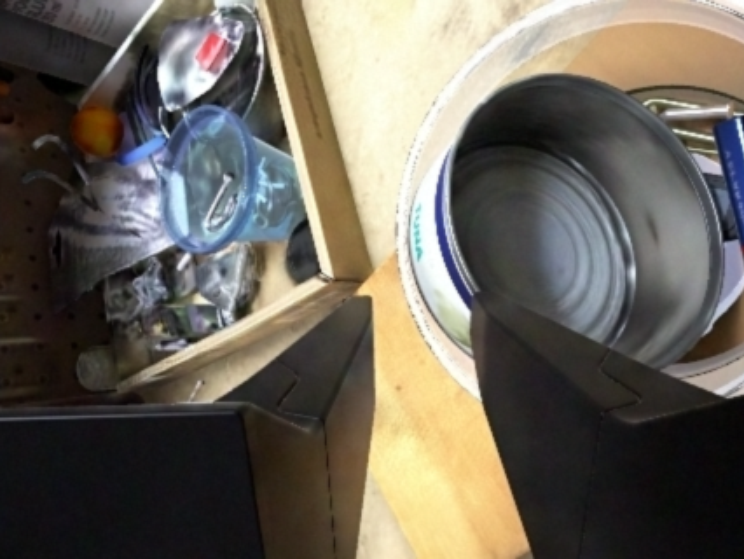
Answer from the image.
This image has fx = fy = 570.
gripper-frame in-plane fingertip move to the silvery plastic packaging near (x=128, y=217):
Left: 18.7 centimeters and down: 7.5 centimeters.
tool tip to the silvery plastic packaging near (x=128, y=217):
36.2 centimeters.
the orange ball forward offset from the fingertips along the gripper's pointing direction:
37.1 centimeters.
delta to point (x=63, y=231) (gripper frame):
Left: 26.0 centimeters, down: 9.9 centimeters and forward: 33.9 centimeters.
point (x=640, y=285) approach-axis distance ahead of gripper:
7.5 centimeters.
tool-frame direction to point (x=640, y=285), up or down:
Down.
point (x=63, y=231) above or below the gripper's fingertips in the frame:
Above.
